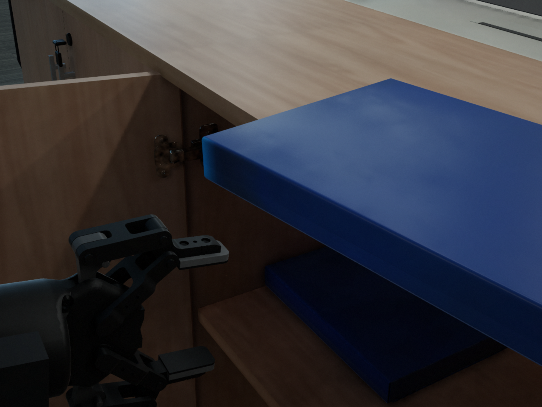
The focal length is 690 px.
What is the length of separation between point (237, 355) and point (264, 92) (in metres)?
0.41

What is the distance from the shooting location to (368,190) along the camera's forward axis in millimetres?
471

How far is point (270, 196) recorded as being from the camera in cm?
50.7

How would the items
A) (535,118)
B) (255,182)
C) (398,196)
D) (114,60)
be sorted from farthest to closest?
1. (114,60)
2. (535,118)
3. (255,182)
4. (398,196)

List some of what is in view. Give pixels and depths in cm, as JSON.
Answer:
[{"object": "blue folder", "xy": [452, 171], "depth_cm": 49.9}]

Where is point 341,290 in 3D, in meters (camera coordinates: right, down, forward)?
(0.110, 0.135, 1.074)

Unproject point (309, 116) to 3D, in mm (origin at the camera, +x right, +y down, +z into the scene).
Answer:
(33, -75, 594)

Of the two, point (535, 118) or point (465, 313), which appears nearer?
point (465, 313)

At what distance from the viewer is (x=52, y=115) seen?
865mm

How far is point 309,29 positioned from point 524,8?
2.923 ft

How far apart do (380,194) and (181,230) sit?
0.58m

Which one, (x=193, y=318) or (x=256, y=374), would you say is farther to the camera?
(x=193, y=318)

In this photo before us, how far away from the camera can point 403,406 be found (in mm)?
910

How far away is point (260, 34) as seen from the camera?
98.8cm

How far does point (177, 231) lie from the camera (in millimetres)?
1006

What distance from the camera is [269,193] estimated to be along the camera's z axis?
0.51 metres

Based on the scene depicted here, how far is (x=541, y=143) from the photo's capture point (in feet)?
1.78

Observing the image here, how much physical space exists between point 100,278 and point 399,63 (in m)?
0.55
